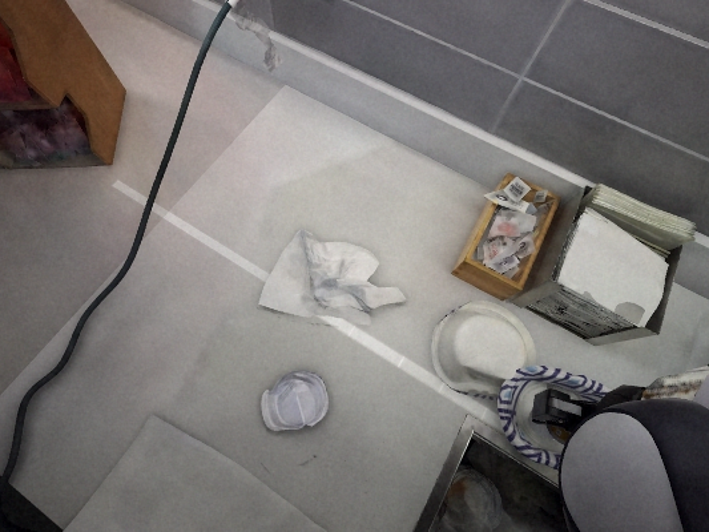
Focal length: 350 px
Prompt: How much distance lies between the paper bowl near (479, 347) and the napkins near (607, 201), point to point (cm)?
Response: 26.4 centimeters

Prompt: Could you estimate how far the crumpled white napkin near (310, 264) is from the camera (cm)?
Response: 54.7 centimeters

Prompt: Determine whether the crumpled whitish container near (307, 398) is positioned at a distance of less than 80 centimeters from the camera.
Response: yes

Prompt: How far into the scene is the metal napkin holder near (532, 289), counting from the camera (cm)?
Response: 50.3 centimeters

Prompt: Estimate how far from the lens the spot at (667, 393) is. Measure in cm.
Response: 28.1 centimeters

